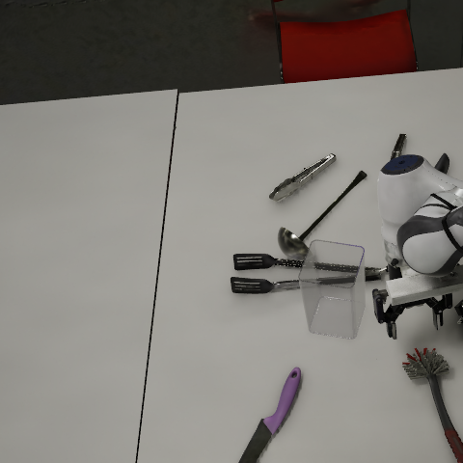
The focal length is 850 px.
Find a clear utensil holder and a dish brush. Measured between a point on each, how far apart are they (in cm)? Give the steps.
Clear utensil holder: pixel (326, 299), depth: about 156.8 cm
Dish brush: pixel (450, 433), depth: about 148.3 cm
Difference in the image plane: about 31.2 cm
Depth difference = 156.8 - 148.3 = 8.5 cm
Distance = sqrt(difference in the image plane^2 + depth difference^2) = sqrt(31.2^2 + 8.5^2) = 32.3 cm
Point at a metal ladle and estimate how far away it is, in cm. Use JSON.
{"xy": [285, 239], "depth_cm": 174.2}
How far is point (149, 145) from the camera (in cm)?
210.6
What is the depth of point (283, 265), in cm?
177.7
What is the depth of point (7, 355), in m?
1.697
